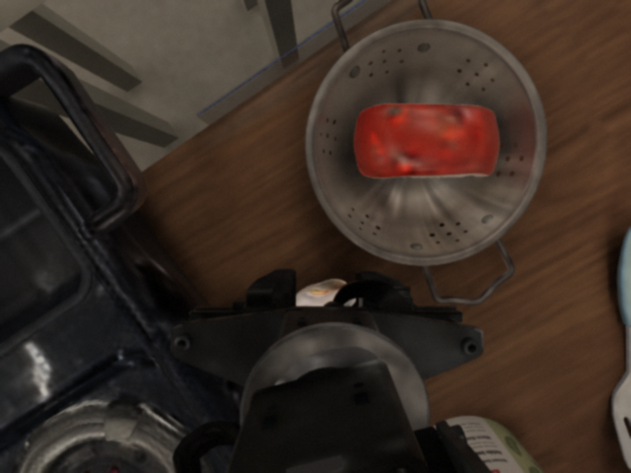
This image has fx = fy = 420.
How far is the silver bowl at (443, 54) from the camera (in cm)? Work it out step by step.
Actual span ≈ 9.7 cm
Opposite edges: (399, 263), (452, 20)
Apparent span = √((452 - 399)² + (263 - 20)²) = 249 px
Distance = focal length × actual span / apparent span = 420 × 9.7 / 249 = 16.4 cm
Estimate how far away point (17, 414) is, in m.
0.169
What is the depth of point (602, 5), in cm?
19.7
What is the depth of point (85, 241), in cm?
16.3
